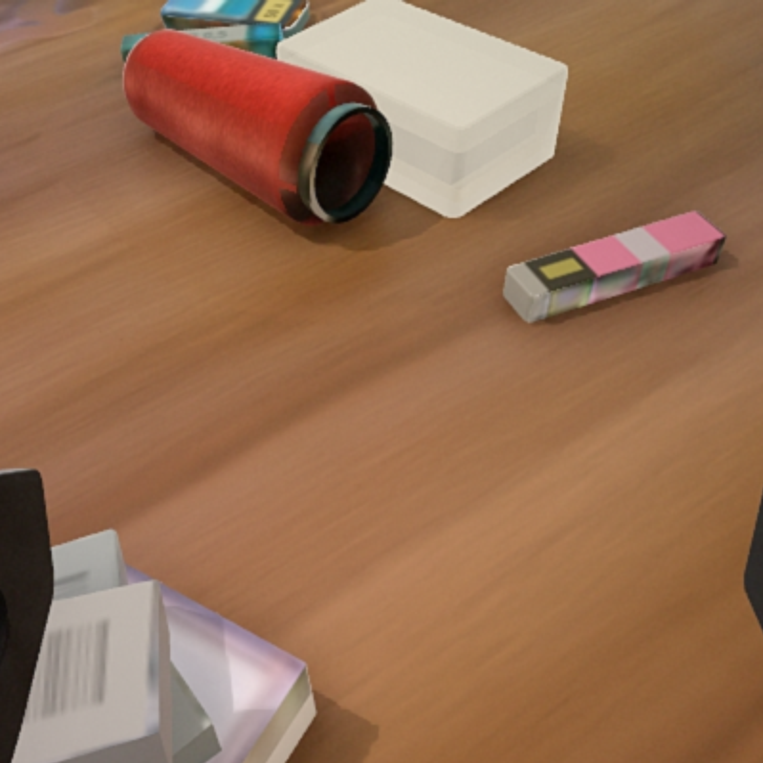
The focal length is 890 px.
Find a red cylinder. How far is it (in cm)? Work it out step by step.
Position in the image: (310, 115)
Edges: (220, 173), (291, 65)
Size in pixels = √((291 − 220)² + (173 − 65)²) = 129 px
Real size ≈ 4.7 cm
Depth = focal length × real size ÷ size in pixels = 890 × 4.7 ÷ 129 = 32.4 cm
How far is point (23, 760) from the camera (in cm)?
14.1
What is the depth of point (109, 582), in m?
0.174
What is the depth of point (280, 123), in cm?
30.0
